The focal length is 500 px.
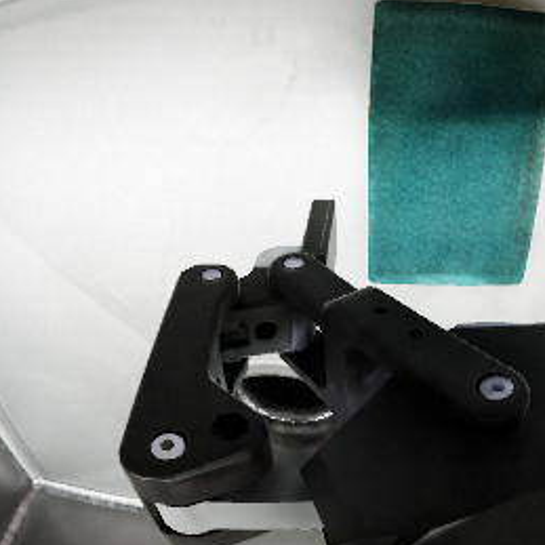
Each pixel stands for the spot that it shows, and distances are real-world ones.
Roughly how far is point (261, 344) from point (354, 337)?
0.03 metres

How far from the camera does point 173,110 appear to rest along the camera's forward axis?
20.7 cm

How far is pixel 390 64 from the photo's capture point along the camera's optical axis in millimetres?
161

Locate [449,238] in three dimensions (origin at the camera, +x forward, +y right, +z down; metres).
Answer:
(0.196, 0.073, -0.013)

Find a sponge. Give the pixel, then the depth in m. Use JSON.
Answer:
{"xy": [430, 167], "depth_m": 0.180}

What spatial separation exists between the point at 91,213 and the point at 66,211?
0.02 m

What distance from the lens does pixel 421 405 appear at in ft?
0.25

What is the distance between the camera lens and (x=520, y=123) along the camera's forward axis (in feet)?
0.54

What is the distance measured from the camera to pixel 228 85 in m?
0.20

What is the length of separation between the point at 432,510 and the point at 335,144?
0.17 metres

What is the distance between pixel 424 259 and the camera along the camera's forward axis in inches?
8.00

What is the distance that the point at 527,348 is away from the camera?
0.278ft

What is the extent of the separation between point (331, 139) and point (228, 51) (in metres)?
0.06

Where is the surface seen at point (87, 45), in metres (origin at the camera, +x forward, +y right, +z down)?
(0.197, -0.088, -0.096)

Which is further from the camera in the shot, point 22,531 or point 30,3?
point 22,531

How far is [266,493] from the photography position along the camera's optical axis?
74 mm
